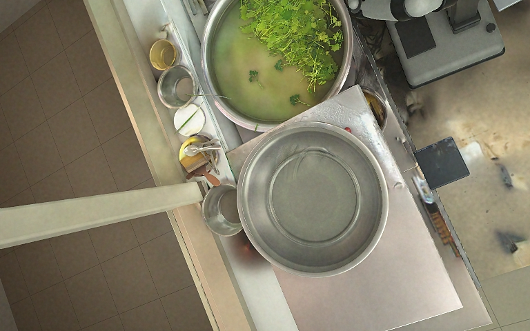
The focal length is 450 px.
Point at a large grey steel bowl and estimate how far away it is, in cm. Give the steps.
Position in the image: (324, 218)
Endpoints: (312, 120), (312, 277)
Size in the image = 277 - 120 = 157 px
Real size ≈ 53.7 cm
Distance from the camera = focal length * real size / size in the image = 450 * 53.7 / 157 = 153.9 cm
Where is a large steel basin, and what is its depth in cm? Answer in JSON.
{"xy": [228, 56], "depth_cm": 193.3}
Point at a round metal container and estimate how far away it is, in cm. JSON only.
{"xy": [171, 85], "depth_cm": 193.4}
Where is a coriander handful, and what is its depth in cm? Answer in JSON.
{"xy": [319, 49], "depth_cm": 177.8}
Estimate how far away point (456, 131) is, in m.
2.422
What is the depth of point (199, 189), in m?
1.843
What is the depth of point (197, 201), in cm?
180.1
